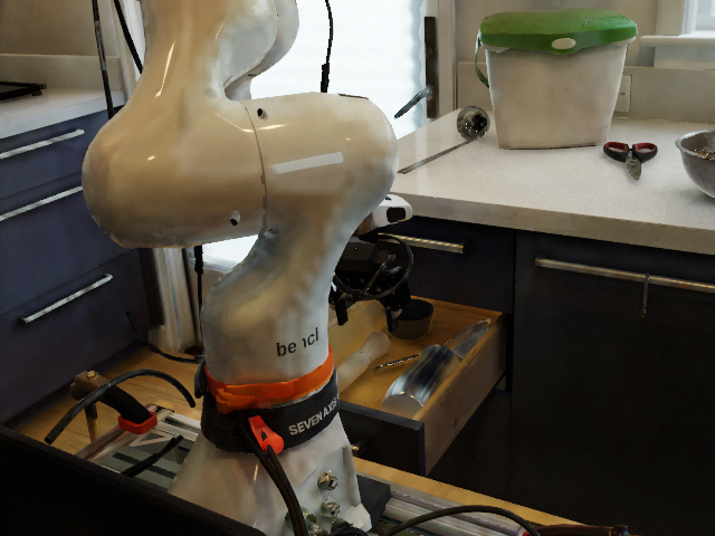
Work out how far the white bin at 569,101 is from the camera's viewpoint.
About 4.6 ft.

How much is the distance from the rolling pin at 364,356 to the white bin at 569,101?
About 1.9 ft.

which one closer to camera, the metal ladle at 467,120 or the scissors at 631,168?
The scissors.

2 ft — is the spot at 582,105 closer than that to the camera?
Nope.

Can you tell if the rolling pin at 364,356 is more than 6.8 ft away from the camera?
Nope.

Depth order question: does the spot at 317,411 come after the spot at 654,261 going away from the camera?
Nope.

